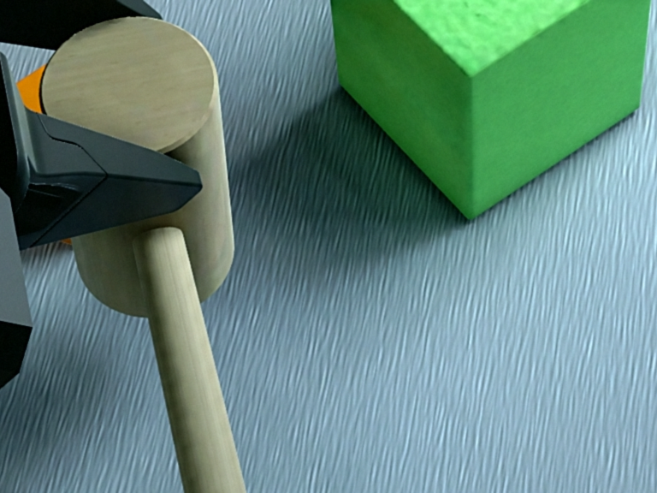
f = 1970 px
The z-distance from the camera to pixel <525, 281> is 20in.
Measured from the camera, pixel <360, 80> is 20in away.
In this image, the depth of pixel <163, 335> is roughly 16in.
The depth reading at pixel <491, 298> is 20in.
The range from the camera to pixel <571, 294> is 20in.
